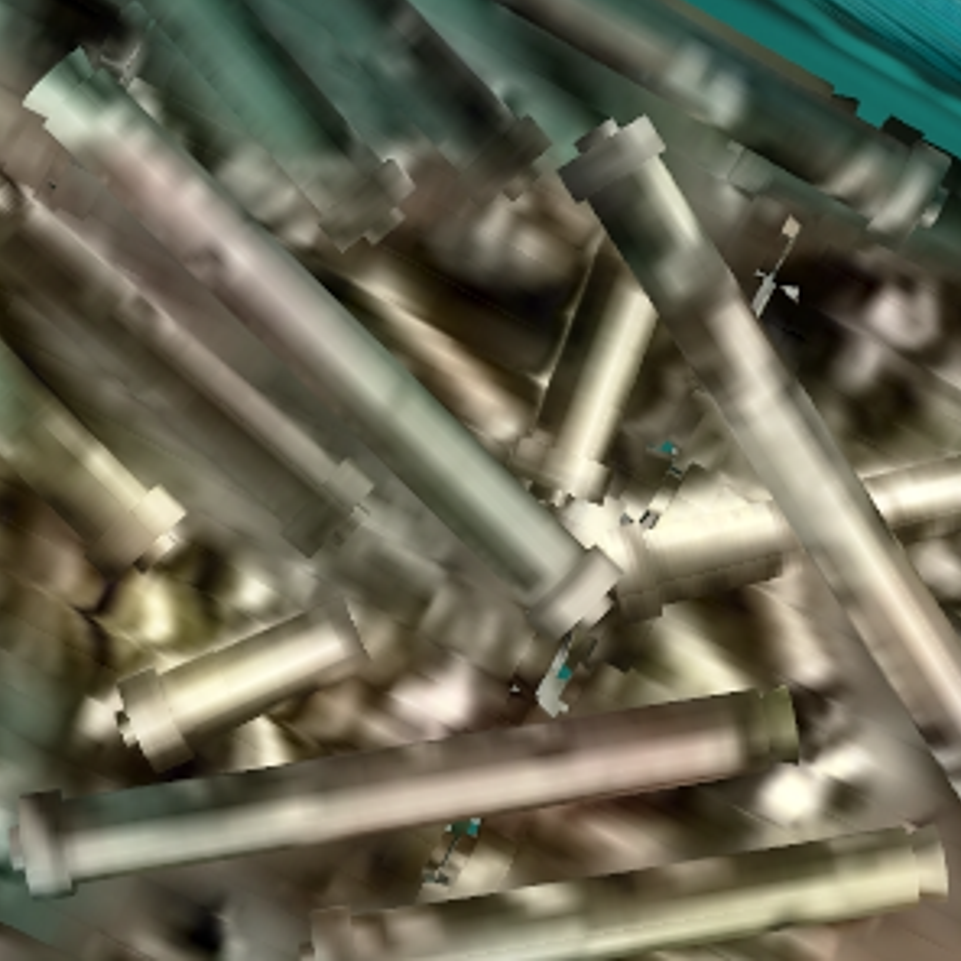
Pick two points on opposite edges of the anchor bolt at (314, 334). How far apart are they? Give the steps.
True size: about 7.7 cm
Opposite edges: (51, 71), (600, 620)
Apparent size = sqrt((600 - 51)^2 + (620 - 71)^2) = 776 px
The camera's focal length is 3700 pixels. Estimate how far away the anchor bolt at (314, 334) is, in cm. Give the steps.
Distance from the camera = focal length * true size / apparent size = 3700 * 7.7 / 776 = 36.7 cm
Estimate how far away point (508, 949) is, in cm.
37.0
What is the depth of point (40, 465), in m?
0.37
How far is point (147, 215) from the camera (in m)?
0.37
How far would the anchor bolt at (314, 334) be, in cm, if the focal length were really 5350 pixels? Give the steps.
Distance from the camera = focal length * true size / apparent size = 5350 * 7.7 / 776 = 53.1 cm
